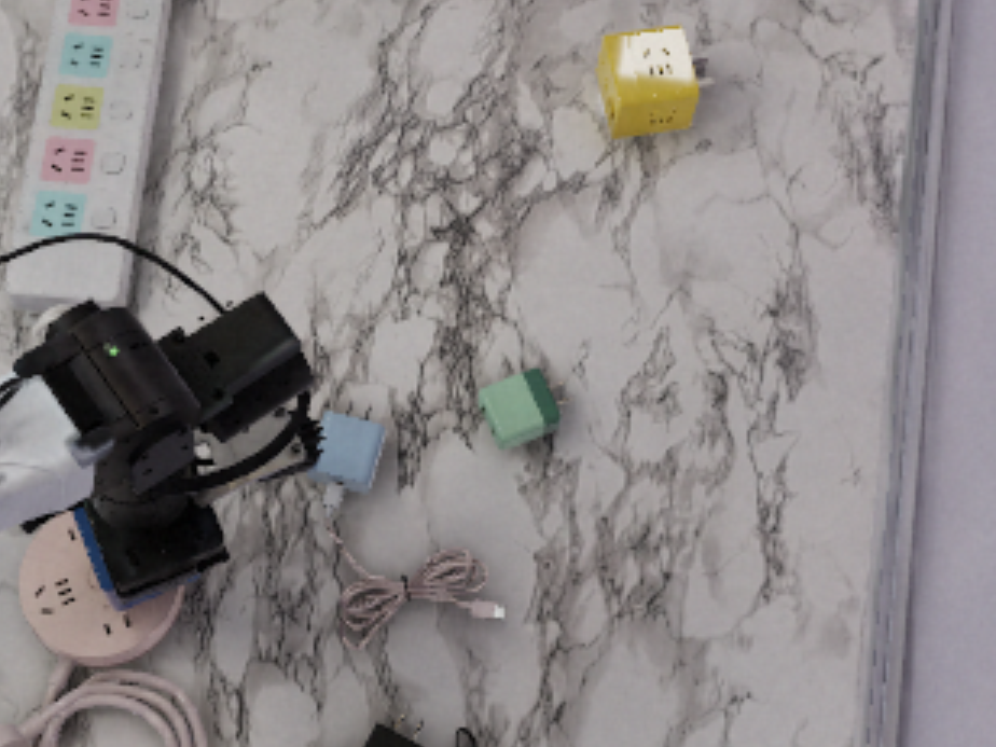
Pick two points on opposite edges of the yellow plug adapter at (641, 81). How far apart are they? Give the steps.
Actual size ~ 7.9 cm
Endpoints: (598, 88), (704, 72)
Size in pixels = sqrt((704 - 598)**2 + (88 - 72)**2) = 107 px
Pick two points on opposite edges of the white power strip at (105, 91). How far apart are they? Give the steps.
Actual size ~ 8.3 cm
Endpoints: (42, 80), (157, 101)
Size in pixels = sqrt((157 - 42)**2 + (101 - 80)**2) = 117 px
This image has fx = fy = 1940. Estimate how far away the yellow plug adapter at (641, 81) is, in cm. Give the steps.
Depth = focal length * actual size / size in pixels = 1940 * 7.9 / 107 = 143.2 cm
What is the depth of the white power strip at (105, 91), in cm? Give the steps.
Depth = focal length * actual size / size in pixels = 1940 * 8.3 / 117 = 137.6 cm
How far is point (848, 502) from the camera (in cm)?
132.2
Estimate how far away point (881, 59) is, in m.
1.477
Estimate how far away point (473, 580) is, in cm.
128.1
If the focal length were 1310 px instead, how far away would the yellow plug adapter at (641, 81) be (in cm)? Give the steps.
Depth = focal length * actual size / size in pixels = 1310 * 7.9 / 107 = 96.7 cm
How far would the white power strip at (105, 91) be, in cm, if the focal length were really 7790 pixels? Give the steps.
Depth = focal length * actual size / size in pixels = 7790 * 8.3 / 117 = 552.6 cm
